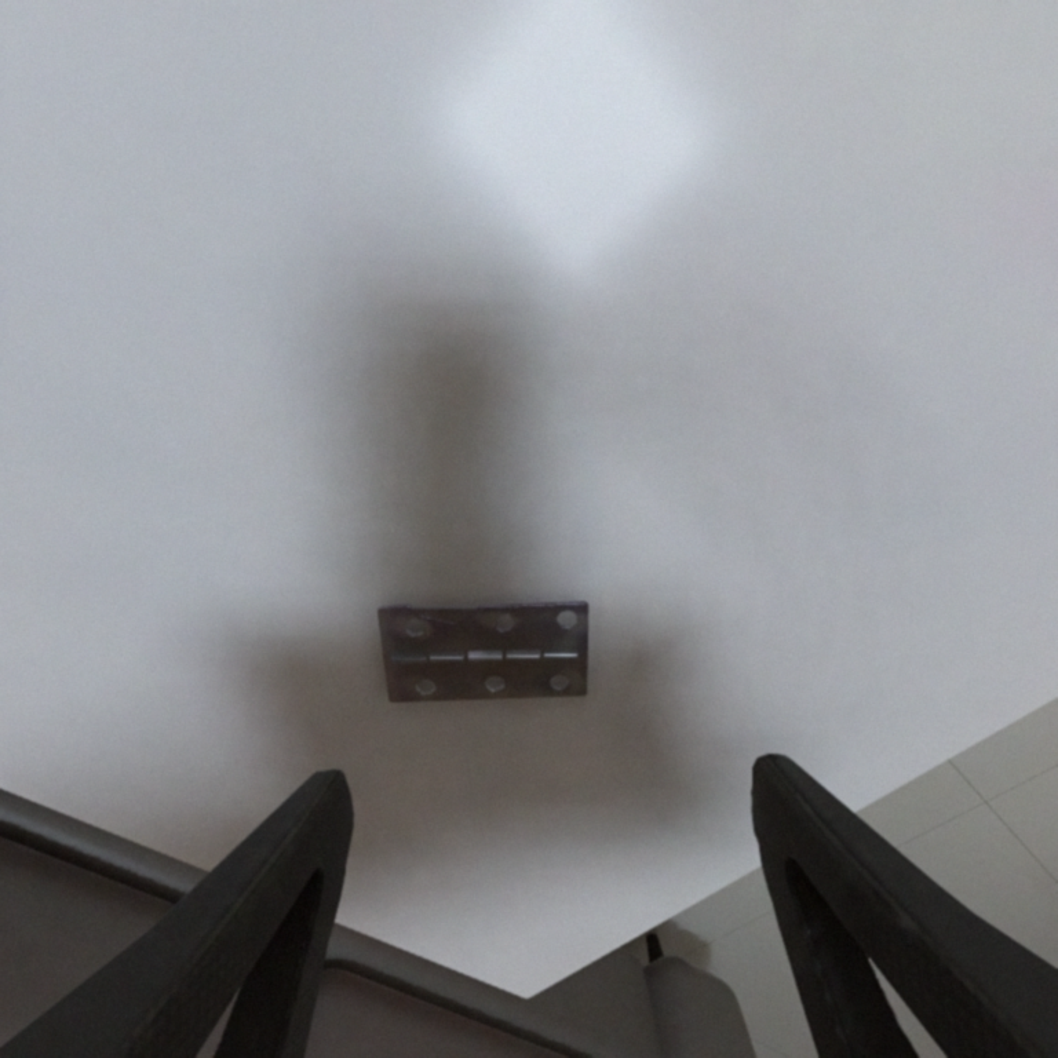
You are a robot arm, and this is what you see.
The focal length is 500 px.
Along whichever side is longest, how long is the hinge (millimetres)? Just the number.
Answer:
55
